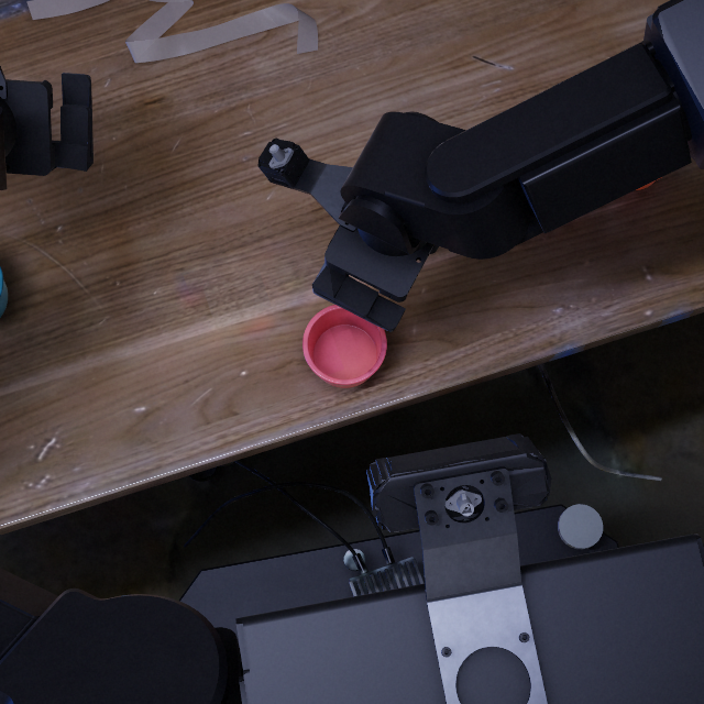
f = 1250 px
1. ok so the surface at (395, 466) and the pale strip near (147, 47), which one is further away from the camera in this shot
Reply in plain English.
The pale strip near (147, 47), it's more distant.
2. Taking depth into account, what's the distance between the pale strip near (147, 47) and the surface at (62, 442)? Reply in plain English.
About 36.5 cm.
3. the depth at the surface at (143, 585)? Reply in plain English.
Maybe 187.0 cm.
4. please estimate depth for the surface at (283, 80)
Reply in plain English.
It's about 113.4 cm away.
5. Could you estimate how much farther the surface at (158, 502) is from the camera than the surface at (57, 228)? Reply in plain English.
About 80.7 cm further away.
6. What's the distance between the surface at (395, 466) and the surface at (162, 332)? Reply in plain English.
About 45.8 cm apart.
